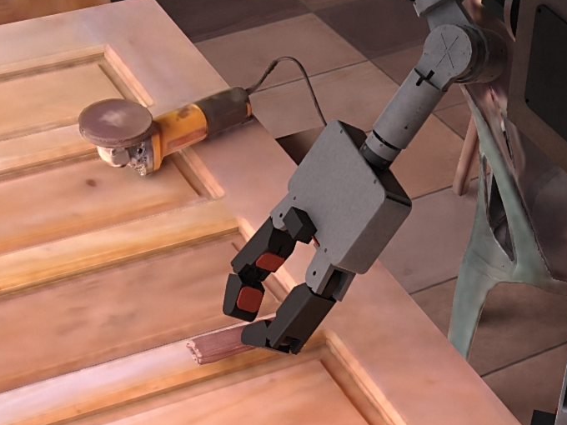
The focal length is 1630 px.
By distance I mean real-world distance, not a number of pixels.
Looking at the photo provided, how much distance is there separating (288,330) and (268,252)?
12.8 centimetres

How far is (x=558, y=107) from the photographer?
2.013 m

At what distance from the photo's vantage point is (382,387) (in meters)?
2.053

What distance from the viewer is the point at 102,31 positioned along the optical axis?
275.1 centimetres

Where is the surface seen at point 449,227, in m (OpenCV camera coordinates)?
(0.397, 0.037, 3.895)

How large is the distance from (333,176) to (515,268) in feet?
3.914

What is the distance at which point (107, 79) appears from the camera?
2.644 metres

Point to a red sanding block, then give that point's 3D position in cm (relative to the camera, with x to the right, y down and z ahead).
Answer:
[203, 348], at (-9.9, 17.0, 202.9)

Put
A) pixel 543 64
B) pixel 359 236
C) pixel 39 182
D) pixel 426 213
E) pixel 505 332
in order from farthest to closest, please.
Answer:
1. pixel 426 213
2. pixel 505 332
3. pixel 39 182
4. pixel 543 64
5. pixel 359 236

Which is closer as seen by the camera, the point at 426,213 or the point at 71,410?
the point at 71,410

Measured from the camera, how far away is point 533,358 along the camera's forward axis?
3518 mm

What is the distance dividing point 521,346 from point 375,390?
5.091ft

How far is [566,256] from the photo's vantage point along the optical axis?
312.7 cm

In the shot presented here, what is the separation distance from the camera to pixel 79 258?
2.248 meters

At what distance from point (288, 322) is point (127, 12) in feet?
3.306

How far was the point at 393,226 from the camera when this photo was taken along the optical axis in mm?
1906

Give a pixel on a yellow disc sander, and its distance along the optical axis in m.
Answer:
(110, 127), 2.352 m

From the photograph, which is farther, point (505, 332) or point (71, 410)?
point (505, 332)

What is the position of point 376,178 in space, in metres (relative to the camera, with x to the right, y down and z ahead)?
(0.109, -0.039, 1.902)
